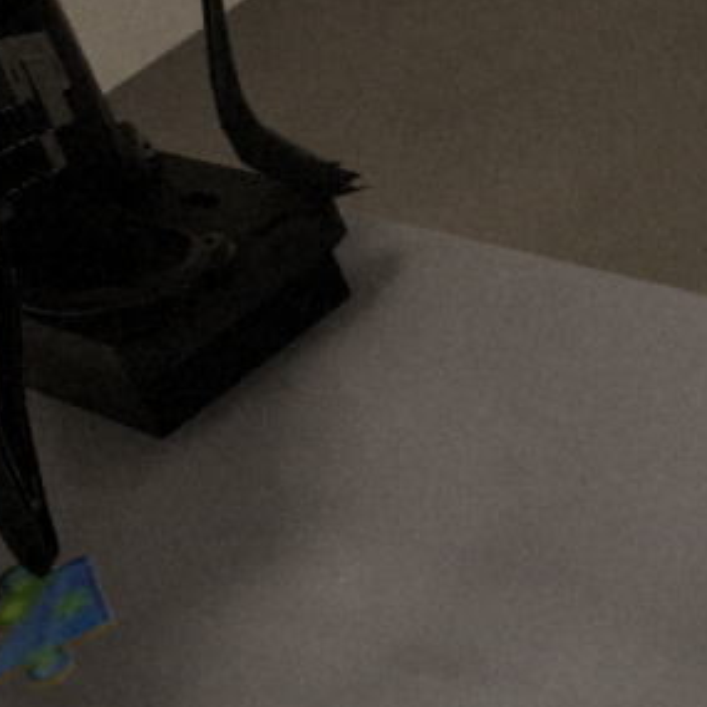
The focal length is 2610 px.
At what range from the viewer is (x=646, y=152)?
7.676ft

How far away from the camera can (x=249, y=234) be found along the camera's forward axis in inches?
24.82

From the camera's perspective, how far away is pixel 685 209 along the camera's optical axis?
7.290 feet

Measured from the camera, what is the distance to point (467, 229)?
2344 millimetres

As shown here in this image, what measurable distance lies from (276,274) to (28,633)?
137 millimetres

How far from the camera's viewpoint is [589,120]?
243.9 centimetres

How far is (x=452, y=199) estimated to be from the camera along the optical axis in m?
2.406

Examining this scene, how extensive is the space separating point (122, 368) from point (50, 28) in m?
0.100

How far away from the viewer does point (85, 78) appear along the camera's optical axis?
0.669 m

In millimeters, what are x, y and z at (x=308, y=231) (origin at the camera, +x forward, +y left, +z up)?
(625, 11, 29)

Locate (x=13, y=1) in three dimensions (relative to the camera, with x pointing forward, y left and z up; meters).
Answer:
(0.655, 0.085, 0.088)

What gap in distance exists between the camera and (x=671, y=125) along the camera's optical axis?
2.367 metres

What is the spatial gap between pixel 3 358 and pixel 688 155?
1808mm

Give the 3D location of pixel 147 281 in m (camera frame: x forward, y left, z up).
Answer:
(0.585, 0.046, 0.016)

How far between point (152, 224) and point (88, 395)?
1.92 inches

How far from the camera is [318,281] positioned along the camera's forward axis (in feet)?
2.107
